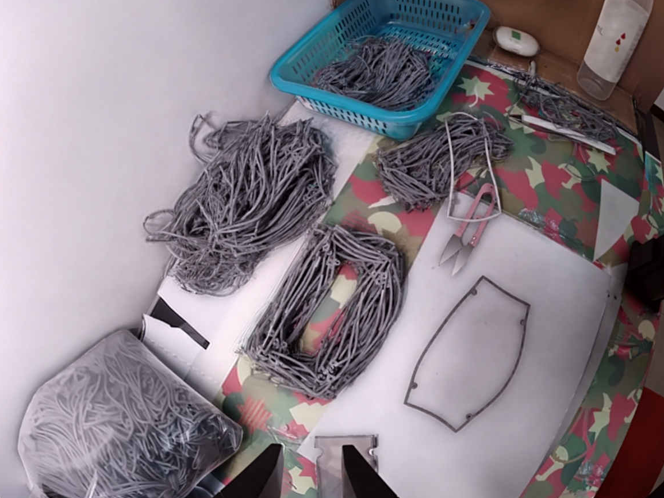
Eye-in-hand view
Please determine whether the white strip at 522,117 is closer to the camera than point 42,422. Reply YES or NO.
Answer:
NO
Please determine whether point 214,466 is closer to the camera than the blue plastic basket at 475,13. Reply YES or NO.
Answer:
YES
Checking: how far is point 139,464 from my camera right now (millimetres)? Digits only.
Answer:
149
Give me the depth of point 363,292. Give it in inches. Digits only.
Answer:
10.0
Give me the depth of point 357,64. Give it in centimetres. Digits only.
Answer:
33.8
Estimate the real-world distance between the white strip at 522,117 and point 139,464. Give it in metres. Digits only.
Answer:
0.528
